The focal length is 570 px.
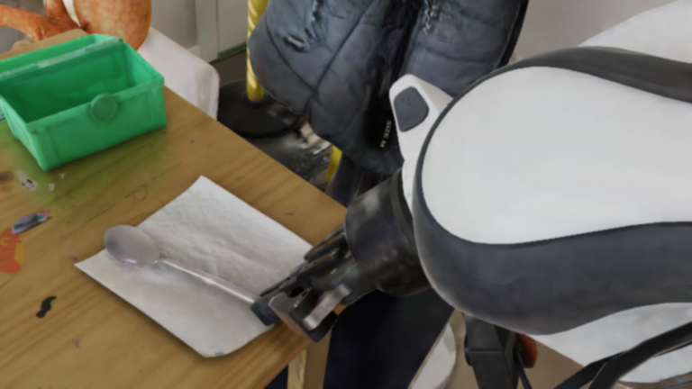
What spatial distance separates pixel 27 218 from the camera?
505 mm

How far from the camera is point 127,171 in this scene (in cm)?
56.1

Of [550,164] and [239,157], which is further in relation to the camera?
[239,157]

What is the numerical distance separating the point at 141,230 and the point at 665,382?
40.9 centimetres

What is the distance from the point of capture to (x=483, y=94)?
0.191 metres

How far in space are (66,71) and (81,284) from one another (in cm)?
23.5

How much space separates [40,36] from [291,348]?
108.4 centimetres

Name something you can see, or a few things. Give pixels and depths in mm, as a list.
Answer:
- silver spoon [140, 245]: 493 mm
- green box [59, 106]: 593 mm

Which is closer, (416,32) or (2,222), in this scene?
(2,222)

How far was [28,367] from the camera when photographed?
41.1 centimetres

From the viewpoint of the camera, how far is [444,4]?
79.0cm

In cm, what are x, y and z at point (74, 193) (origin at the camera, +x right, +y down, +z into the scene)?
(-25.2, -0.1, 53.3)

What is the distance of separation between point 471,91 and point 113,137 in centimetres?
46.9

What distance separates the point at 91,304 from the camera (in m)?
0.453

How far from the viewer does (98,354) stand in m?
0.425

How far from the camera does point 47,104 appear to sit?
1.913 ft

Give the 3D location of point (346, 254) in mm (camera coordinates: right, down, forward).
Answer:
(0, 41, 389)
